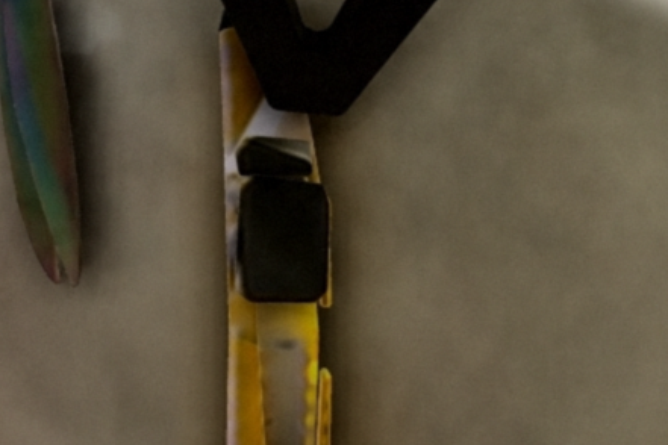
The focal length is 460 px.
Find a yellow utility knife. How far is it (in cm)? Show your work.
Pixel: (284, 356)
Endpoints: (228, 343), (317, 342)
Size in the image = √((317 - 228)² + (343 - 342)²) = 89 px
Physical size ≈ 1.6 cm
Depth = focal length · physical size / size in the image = 460 · 1.6 / 89 = 8.3 cm
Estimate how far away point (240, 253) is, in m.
0.08
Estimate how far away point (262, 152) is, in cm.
8.4
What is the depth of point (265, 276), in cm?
8.1
